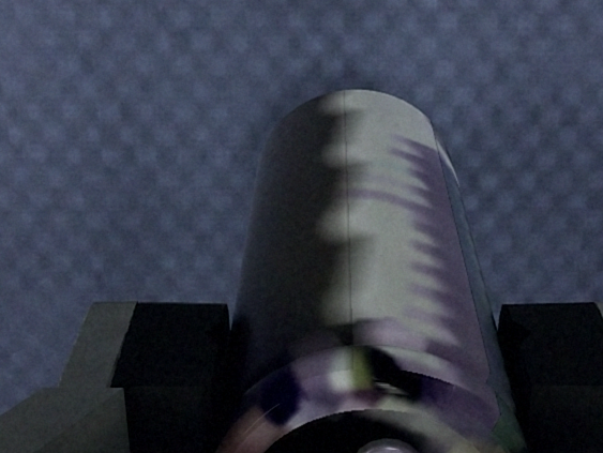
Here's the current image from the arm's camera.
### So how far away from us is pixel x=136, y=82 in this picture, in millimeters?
~177 millimeters

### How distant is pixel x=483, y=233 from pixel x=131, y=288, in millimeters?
~69 millimeters

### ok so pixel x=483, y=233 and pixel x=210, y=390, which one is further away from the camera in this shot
Pixel x=483, y=233

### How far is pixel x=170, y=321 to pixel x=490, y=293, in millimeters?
~106 millimeters

